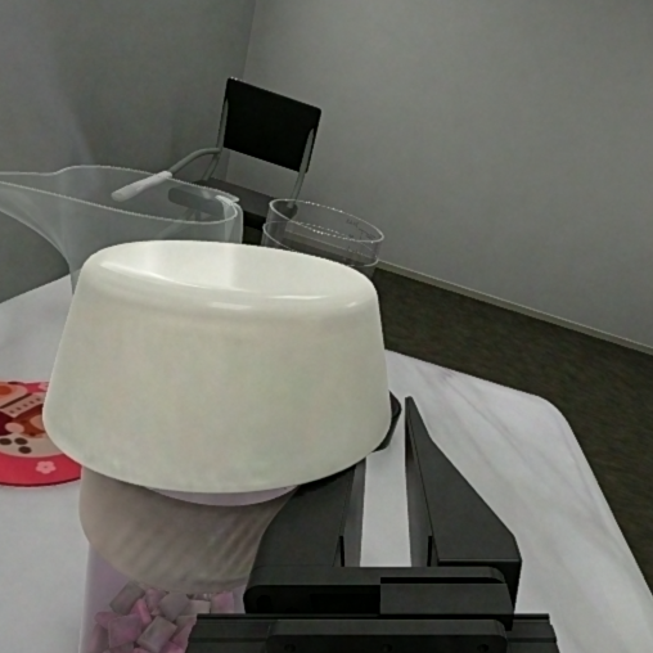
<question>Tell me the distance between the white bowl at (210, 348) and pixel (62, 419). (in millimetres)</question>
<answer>Looks like 49 millimetres.</answer>
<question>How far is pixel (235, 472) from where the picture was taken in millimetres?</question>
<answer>128 millimetres, roughly.</answer>
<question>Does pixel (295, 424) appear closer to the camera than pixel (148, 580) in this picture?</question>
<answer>yes</answer>
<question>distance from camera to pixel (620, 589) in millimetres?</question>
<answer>Looks like 359 millimetres.</answer>
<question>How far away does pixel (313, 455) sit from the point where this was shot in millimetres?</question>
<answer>I'd say 135 millimetres.</answer>
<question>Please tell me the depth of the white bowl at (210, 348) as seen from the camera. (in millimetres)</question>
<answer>127 millimetres or so.</answer>
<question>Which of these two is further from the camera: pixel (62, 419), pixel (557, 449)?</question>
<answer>Pixel (557, 449) sits farther back.</answer>
